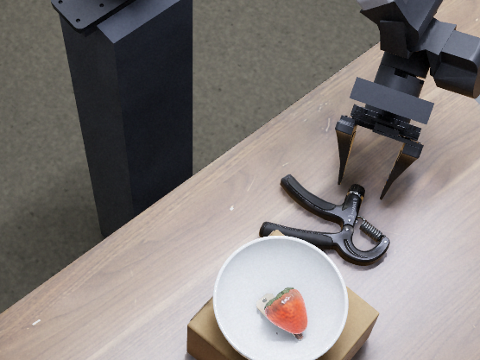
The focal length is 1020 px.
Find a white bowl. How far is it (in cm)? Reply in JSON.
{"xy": [238, 275], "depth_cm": 109.5}
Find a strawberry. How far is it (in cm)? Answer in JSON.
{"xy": [291, 320], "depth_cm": 105.9}
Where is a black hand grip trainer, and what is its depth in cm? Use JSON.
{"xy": [348, 249], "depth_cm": 123.5}
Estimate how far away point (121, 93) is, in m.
1.50
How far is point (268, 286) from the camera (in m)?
1.11
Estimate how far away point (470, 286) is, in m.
1.24
